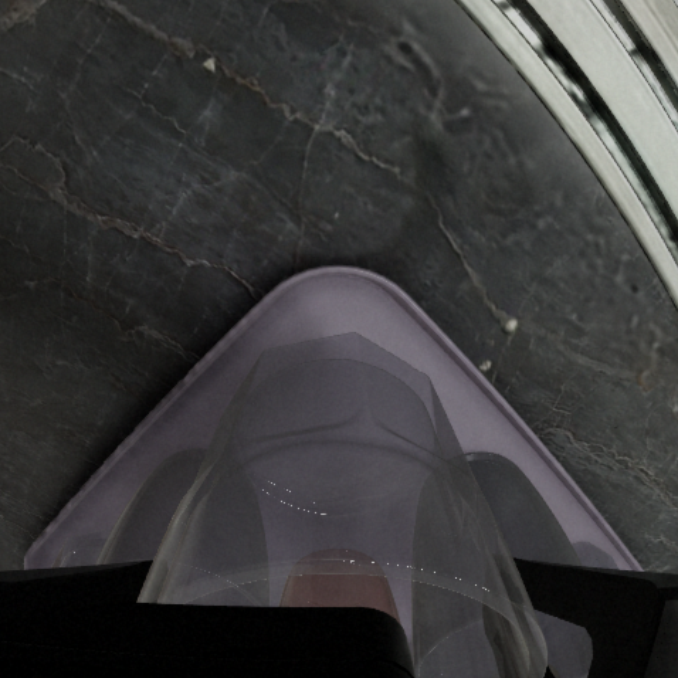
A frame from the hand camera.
does the point at x=446, y=6 sit closer to the lens than the point at x=319, y=614 does
no
does the point at x=17, y=376 sit closer to the lens than the point at x=566, y=602 does
no
does the point at x=451, y=221 sit closer to the lens than the point at x=115, y=578 does
no
